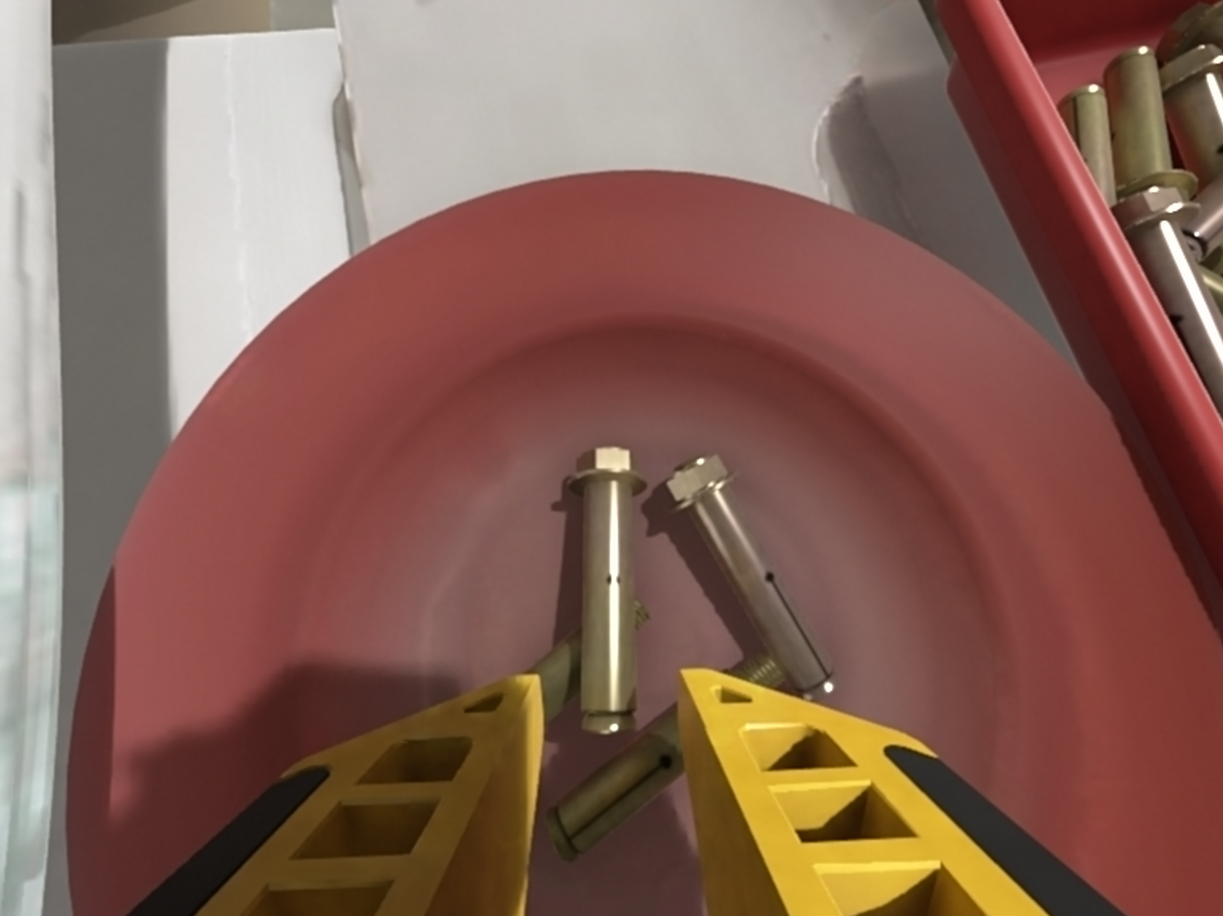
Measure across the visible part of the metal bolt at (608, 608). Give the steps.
Real size ≈ 5.8 cm
Edges: (608, 448), (608, 733)
Apparent size = 733 − 448 = 285 px
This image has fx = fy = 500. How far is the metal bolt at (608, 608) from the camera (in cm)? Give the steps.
Distance from the camera = focal length × real size ÷ apparent size = 500 × 5.8 ÷ 285 = 10.2 cm
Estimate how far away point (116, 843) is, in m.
0.089
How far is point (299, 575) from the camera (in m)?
0.102
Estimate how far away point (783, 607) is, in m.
0.110
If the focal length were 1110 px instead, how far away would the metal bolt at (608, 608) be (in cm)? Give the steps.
Distance from the camera = focal length × real size ÷ apparent size = 1110 × 5.8 ÷ 285 = 22.6 cm
